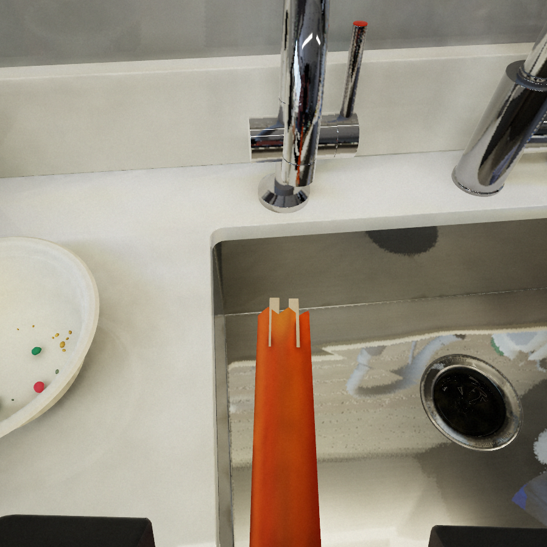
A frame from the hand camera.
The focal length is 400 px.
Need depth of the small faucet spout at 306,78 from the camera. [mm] About 171mm.
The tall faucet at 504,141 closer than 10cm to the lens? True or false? false
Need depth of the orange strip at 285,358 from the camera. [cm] Its depth is about 18.1cm.
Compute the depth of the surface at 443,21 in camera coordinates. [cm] Close to 35.5cm.
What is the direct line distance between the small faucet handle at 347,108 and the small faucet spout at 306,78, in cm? ~17.6cm
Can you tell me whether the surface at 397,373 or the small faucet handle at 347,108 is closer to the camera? The small faucet handle at 347,108, I think.
